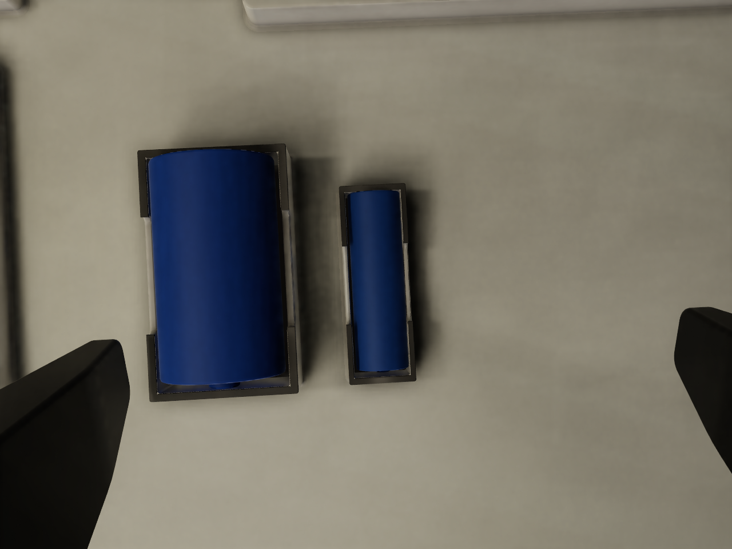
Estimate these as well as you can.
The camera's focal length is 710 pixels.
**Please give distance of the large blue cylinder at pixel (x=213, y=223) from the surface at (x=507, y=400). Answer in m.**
~0.099 m

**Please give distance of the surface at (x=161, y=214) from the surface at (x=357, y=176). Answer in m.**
~0.059 m

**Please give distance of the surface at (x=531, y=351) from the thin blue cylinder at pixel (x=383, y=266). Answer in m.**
~0.053 m

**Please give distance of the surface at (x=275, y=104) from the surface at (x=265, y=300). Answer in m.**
~0.063 m

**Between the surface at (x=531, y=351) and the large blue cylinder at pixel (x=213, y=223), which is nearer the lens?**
Pretty sure it's the large blue cylinder at pixel (x=213, y=223).

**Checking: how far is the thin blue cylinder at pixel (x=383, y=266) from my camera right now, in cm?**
Approximately 19.2 cm.

